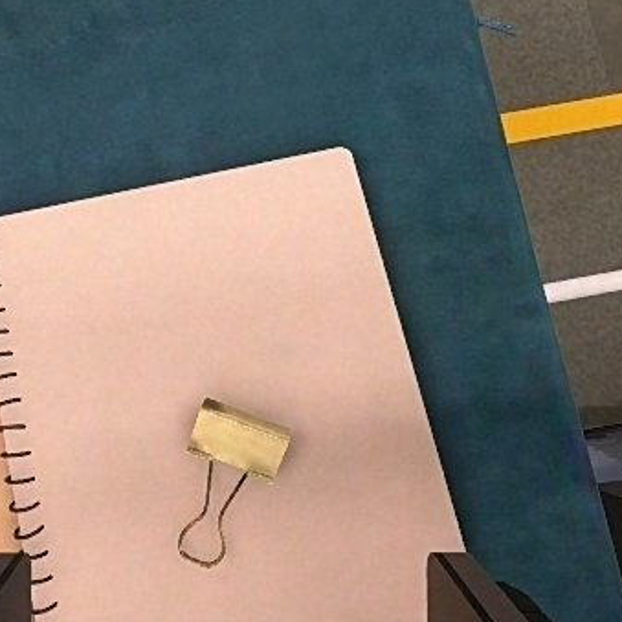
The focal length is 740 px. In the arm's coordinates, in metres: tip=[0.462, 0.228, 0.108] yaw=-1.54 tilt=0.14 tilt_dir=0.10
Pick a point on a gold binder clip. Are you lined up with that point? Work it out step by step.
Gold binder clip: at (250, 454)
Spot straight below the gripper: (229, 488)
Offset right in the picture ≈ 0.007 m
Offset up in the picture ≈ 0.013 m
Picture right, in the arm's axes = (cos(yaw), sin(yaw)) = (cos(-1.54), sin(-1.54)) = (0.031, -1.000)
Picture up, in the arm's axes = (-sin(yaw), cos(yaw)) = (1.000, 0.031)
Move = offset right * picture right + offset up * picture up = 0.007 * (0.031, -1.000) + 0.013 * (1.000, 0.031) = (0.013, -0.007) m
New position = tip + move = (0.462, 0.228) + (0.013, -0.007) = (0.475, 0.221) m
Distance to move = sqrt(0.013^2 + (-0.007)^2) = 0.015 m
Lined up (within 0.02 m)? 0.015 < 0.02, so yes
